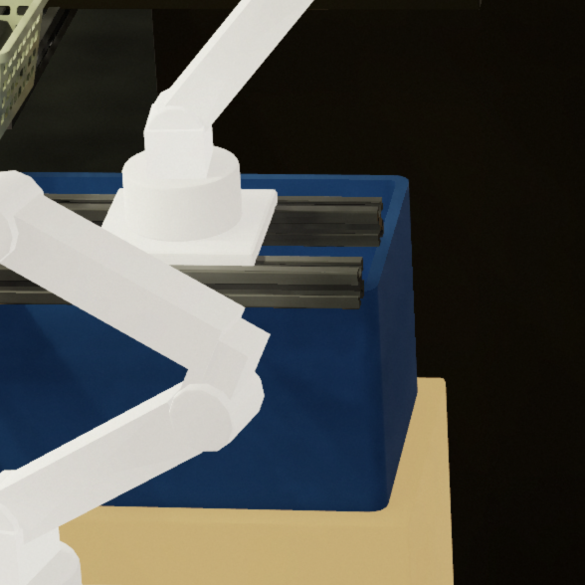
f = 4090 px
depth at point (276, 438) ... 3.2m.
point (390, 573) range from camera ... 3.2m.
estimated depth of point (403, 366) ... 3.3m.
